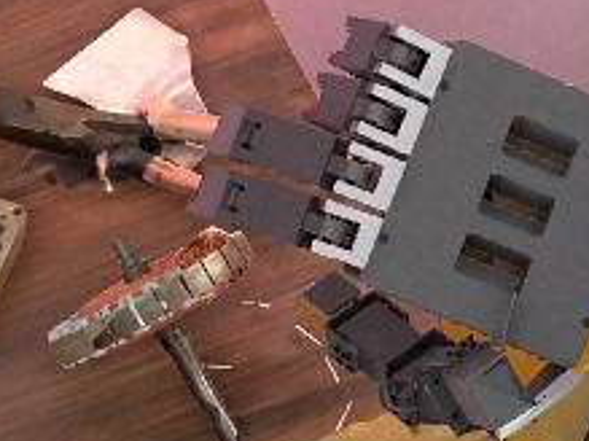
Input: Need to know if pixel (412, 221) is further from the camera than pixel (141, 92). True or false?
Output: false
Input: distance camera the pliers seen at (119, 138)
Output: 2.21 m
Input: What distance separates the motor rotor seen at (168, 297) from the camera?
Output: 2.05 m
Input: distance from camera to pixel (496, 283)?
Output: 1.85 m
